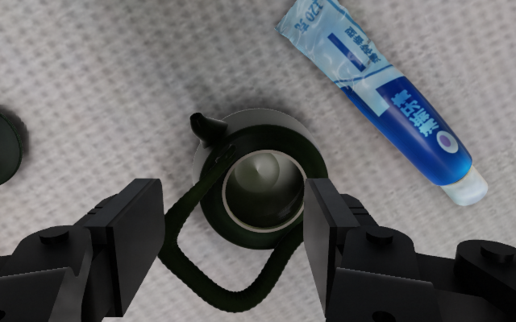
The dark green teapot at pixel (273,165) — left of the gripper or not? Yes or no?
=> No
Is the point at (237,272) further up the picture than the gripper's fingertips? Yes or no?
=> No.
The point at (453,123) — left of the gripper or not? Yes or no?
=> No
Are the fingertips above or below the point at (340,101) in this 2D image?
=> The fingertips appear below the point at (340,101) in the 2D image.
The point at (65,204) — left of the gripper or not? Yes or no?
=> Yes
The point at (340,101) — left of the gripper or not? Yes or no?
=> No
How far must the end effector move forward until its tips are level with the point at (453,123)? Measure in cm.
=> Around 19.6cm to go.
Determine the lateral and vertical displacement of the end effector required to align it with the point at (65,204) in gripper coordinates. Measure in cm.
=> You'd move 14.0cm left and 6.1cm down.
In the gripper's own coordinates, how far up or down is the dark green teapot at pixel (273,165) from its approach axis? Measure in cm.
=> The gripper should go 3.3cm down.
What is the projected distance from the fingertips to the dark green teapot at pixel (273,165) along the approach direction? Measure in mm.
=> Still 175mm.
